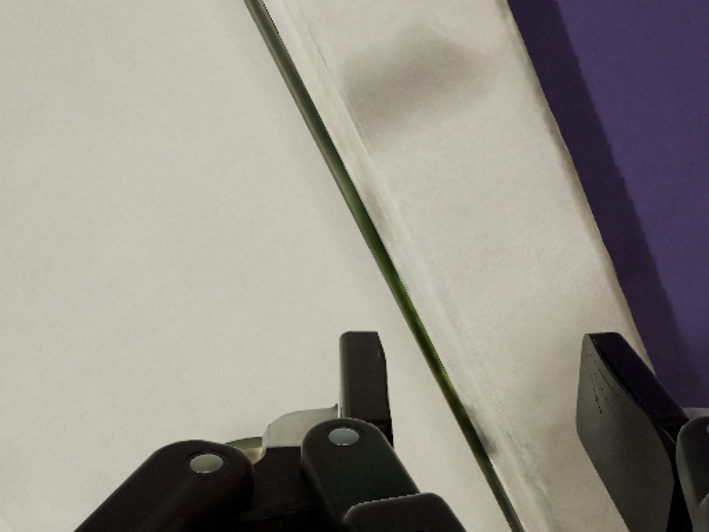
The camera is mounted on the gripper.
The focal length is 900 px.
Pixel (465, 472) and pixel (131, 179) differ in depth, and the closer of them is pixel (131, 179).
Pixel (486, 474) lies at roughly 25 cm from the camera.
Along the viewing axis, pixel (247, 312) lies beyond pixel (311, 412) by 9 cm.
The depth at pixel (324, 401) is 24 cm.
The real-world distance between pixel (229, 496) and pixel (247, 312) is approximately 12 cm.
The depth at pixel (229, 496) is 11 cm.
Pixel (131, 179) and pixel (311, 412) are 10 cm apart.
